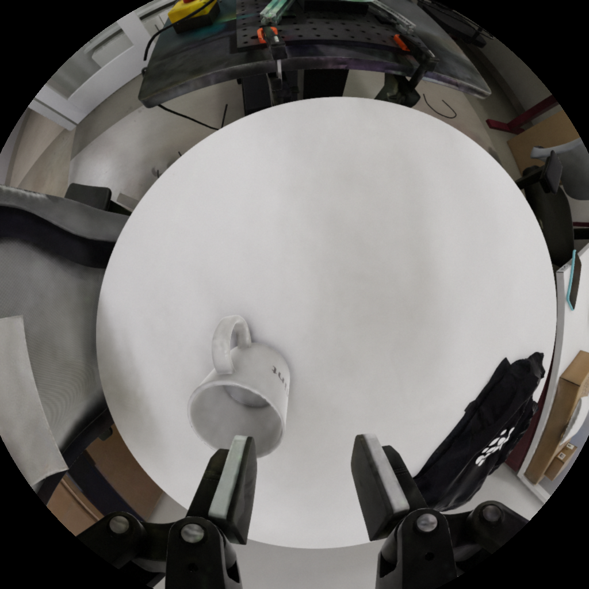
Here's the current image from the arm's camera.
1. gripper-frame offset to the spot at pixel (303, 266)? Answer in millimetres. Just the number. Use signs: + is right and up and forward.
[6, 71, 175]
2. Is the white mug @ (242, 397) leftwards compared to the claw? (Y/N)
Y.
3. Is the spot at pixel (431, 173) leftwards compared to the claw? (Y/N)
N.
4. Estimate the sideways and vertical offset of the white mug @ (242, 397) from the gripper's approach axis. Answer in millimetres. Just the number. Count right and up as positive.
[-66, -82]
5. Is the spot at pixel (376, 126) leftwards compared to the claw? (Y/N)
N.
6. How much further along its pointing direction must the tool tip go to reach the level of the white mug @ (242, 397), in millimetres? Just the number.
163
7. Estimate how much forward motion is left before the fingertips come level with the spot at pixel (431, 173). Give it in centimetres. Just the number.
17.8
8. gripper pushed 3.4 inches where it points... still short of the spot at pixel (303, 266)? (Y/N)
Y.
